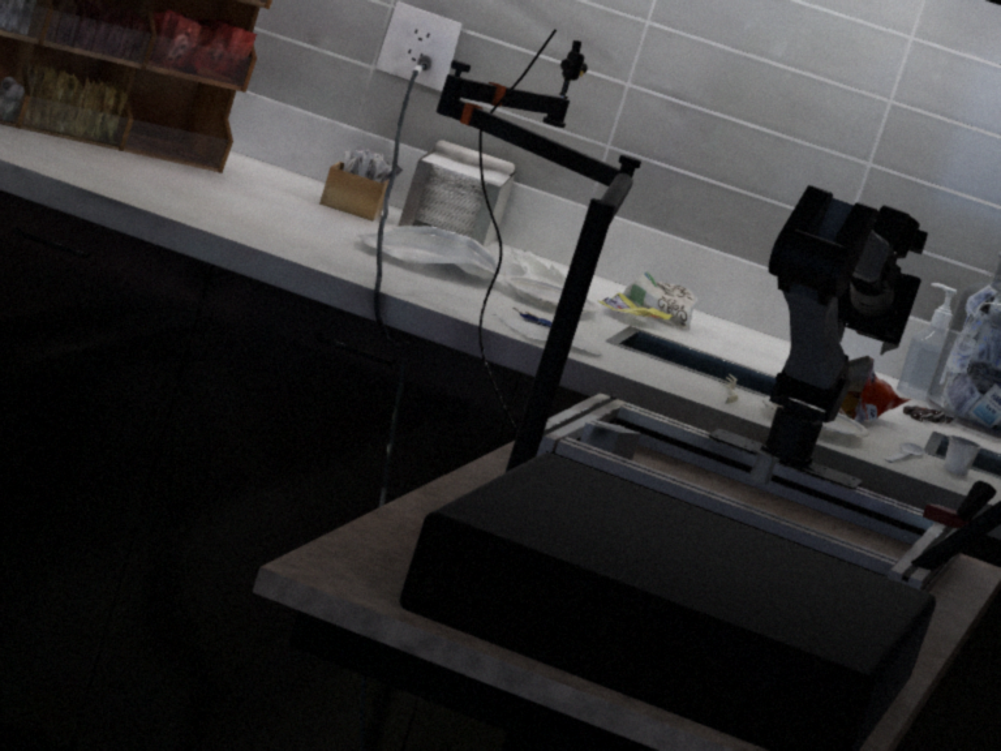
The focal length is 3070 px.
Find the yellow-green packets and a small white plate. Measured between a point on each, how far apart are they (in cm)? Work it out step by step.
Yellow-green packets: pixel (47, 77), depth ≈ 459.6 cm
Small white plate: pixel (528, 291), depth ≈ 443.4 cm
Difference across the image ≈ 78.9 cm
Depth difference = 459.6 - 443.4 = 16.2 cm
Distance = √(difference across the image² + depth difference²) = √(78.9² + 16.2²) = 80.5 cm
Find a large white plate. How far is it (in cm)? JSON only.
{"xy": [446, 252], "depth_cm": 458.1}
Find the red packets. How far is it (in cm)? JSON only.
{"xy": [202, 28], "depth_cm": 463.6}
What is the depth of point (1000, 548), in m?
4.07
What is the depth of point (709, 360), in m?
4.48
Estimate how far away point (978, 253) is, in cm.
475.4
